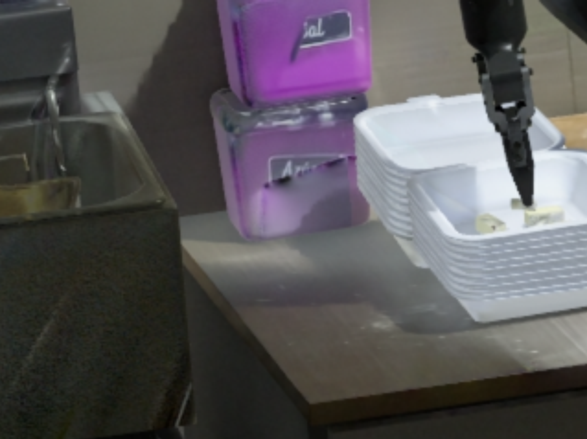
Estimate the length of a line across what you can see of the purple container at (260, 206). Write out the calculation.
Actual span ≈ 9.2 cm
Opposite edges: (286, 128), (302, 234)
Span in the image = √((302 - 286)² + (234 - 128)²) = 107 px
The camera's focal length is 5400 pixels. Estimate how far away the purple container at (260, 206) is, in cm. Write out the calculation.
Distance from the camera = focal length · actual span / span in the image = 5400 · 9.2 / 107 = 464.3 cm
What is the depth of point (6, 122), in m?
4.318
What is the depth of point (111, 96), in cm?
440.7
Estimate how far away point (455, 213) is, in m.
4.271
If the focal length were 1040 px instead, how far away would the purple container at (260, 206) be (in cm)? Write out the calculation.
Distance from the camera = focal length · actual span / span in the image = 1040 · 9.2 / 107 = 89.4 cm
